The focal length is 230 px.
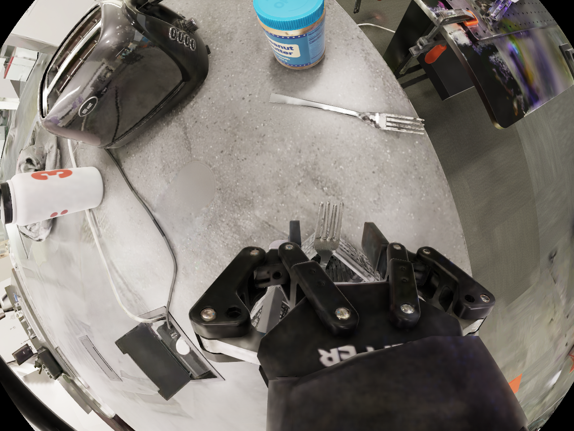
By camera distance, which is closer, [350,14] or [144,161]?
[144,161]

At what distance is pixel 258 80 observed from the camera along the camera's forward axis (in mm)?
292

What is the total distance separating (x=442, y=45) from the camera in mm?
299

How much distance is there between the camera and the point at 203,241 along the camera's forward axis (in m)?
0.35

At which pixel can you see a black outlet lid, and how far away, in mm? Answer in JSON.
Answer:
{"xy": [130, 342], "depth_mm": 390}

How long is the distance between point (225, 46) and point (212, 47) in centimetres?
2.3

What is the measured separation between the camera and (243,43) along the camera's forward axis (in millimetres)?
282

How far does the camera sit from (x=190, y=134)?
323 millimetres

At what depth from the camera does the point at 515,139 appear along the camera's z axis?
0.96m

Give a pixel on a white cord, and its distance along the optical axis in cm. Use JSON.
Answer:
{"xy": [91, 226], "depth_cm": 38.8}

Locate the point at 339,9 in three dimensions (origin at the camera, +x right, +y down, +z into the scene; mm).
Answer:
(82, -322, 248)

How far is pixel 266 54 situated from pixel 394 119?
0.21 m

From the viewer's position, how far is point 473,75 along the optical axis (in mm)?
232

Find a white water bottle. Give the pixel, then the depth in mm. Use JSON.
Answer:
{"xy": [50, 196], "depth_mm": 241}

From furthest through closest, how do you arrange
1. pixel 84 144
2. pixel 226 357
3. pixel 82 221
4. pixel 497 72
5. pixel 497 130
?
pixel 497 130, pixel 82 221, pixel 84 144, pixel 497 72, pixel 226 357

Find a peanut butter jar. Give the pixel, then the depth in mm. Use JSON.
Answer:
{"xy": [294, 45], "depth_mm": 207}

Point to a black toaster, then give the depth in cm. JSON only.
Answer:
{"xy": [113, 105], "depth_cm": 21.7}

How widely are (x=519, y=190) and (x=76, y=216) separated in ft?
7.51

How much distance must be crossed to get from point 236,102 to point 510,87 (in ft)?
1.57

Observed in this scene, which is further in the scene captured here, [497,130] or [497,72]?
[497,130]

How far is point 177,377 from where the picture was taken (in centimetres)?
43.1

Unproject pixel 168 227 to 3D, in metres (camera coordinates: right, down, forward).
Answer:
(-0.207, 0.021, 0.362)

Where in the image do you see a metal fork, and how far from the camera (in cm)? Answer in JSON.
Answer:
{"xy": [328, 248], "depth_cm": 18.6}
